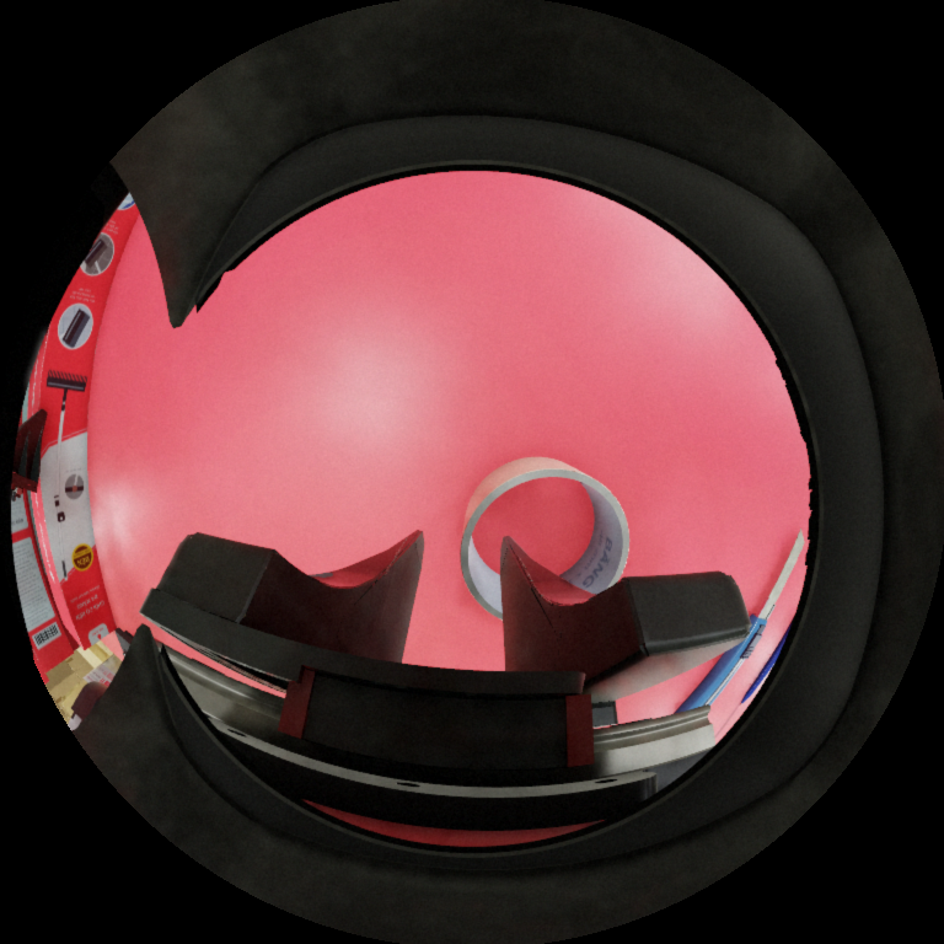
What is the separation between the fingertips and the point at 596,531? Answer: About 3.7 inches
How distant is the beige tape roll located at 602,551 from the gripper fingertips? Answer: About 3.5 inches
